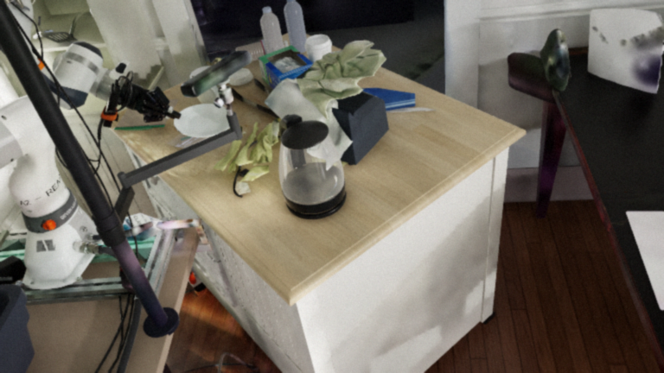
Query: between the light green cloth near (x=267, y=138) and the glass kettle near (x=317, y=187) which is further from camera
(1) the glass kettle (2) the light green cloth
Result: 2
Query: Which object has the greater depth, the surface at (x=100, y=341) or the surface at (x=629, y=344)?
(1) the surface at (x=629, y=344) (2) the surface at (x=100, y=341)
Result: 1
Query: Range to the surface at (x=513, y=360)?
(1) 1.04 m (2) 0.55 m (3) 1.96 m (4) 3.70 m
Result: 3
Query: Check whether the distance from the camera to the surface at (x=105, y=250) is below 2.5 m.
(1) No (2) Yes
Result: 2
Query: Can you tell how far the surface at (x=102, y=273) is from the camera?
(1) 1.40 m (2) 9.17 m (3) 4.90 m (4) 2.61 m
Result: 1
